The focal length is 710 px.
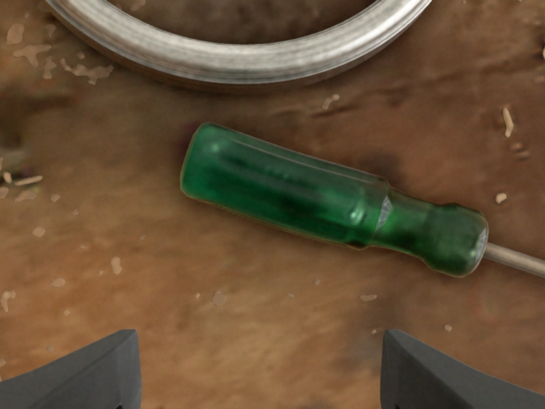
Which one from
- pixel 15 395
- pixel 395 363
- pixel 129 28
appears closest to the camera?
pixel 15 395

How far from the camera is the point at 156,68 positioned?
222 mm

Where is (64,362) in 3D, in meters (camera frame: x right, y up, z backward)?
(-0.029, -0.022, -0.098)

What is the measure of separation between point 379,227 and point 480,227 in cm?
3.2

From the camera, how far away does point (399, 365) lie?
109 millimetres

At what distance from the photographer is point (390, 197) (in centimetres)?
22.0

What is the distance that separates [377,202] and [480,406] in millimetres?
143

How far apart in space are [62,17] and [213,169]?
6.9cm

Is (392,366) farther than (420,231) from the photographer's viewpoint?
No

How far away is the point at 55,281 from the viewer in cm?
22.9

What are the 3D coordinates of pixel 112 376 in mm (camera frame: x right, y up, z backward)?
(-24, -26, -107)

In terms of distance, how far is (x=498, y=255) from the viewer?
0.228 meters

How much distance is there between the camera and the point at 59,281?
229 millimetres

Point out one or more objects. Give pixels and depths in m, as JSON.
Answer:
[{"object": "green handled screwdriver", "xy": [214, 167], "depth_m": 0.214}, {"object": "silver metal ring", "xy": [205, 61], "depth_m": 0.218}]

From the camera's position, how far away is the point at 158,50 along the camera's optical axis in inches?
8.56

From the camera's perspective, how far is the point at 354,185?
21.8 cm

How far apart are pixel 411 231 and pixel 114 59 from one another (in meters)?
0.109

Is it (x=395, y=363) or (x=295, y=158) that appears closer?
(x=395, y=363)
